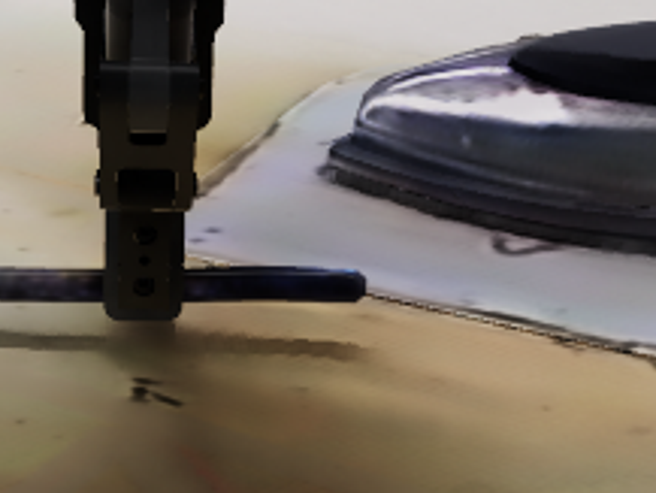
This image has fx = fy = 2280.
Q1. How far from the camera would you say point <204, 22> is? Round it.
A1. 60 cm.

Q2. Which is more close to camera, point <473, 210> or point <7, 276>?
A2. Point <7, 276>.

Q3. Point <609, 164> and the dark pen at <61, 288>: distance? Round it.
A3. 19 cm.

Q4. Can you estimate how far point <606, 264> is from point <569, 258>? Round it.
A4. 1 cm.

Q5. How long would a straight line from point <7, 276> to point <204, 22> be? Round it.
A5. 10 cm.

Q6. How far is the dark pen at <61, 288> from where the picture was taken? Round it.
A6. 64 cm.

Q7. Tell me the distance between the camera and point <645, 243>. Round it.
A7. 74 cm.

Q8. Estimate the distance from the camera to point <569, 258>. Round it.
A8. 72 cm.

